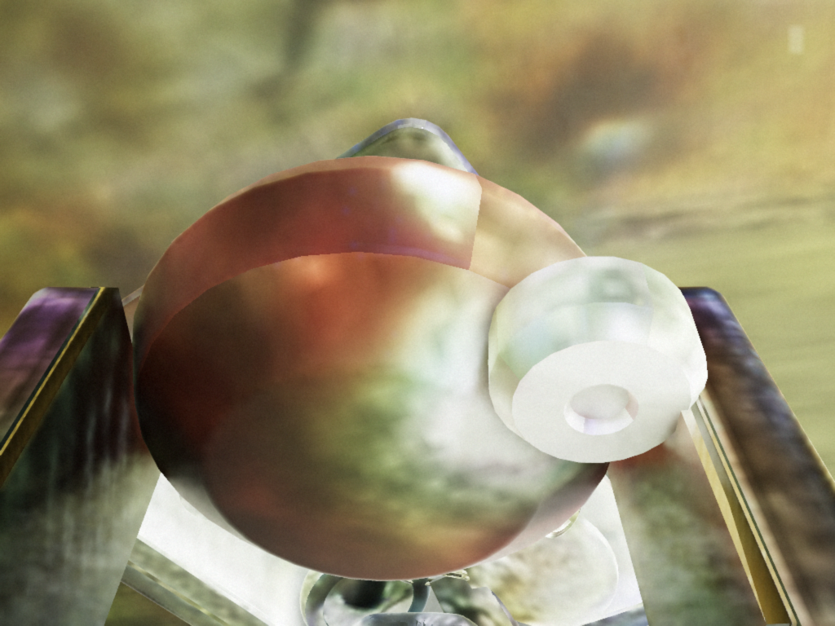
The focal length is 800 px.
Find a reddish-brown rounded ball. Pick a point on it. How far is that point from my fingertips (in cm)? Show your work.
Where the fingertips would meet: at (383, 360), depth ≈ 7.7 cm
Reddish-brown rounded ball: at (337, 407), depth ≈ 6.1 cm
Forward = object depth - fingertip depth = 6.1 - 7.7 = -1.6 cm
Right of the fingertips ≈ -0.3 cm
Down from the fingertips ≈ 0.3 cm
Total distance = √(forward² + right² + down²) = √((-1.6)² + (-0.3)² + 0.3²) = 1.7 cm
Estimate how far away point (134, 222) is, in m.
0.17
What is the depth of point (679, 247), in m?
0.17
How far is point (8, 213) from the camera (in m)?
0.17
